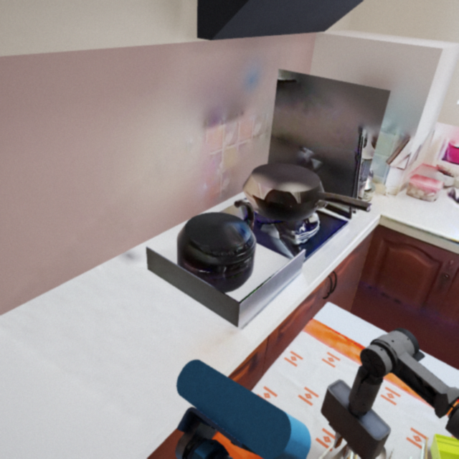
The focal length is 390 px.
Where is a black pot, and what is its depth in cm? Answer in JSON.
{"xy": [223, 257], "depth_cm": 111.8}
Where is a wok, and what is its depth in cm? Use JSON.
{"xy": [283, 193], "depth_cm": 136.2}
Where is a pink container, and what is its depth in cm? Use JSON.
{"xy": [416, 191], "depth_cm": 181.4}
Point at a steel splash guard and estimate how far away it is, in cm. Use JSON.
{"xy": [205, 294], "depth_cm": 112.2}
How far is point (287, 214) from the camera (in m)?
1.39
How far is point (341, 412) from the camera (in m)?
0.80
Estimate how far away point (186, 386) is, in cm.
42.5
